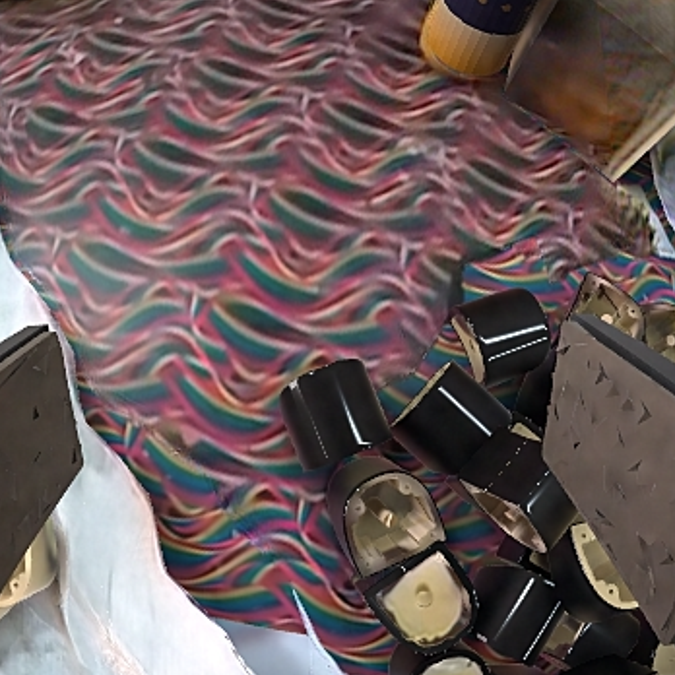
closer: the spot at (115,522) or the spot at (501,76) = the spot at (115,522)
the spot at (584,357) z distance from camera = 0.072 m
closer to viewer the spot at (400,600) vs the spot at (260,499) = the spot at (400,600)
Euclidean the spot at (501,76)–the spot at (555,57) = 0.072 m
depth order the spot at (555,57) vs the spot at (105,450) - farther = the spot at (555,57)
the spot at (105,450) to the spot at (400,600) dist = 0.168 m
spatial distance the spot at (115,522) to the spot at (584,357) = 0.240 m
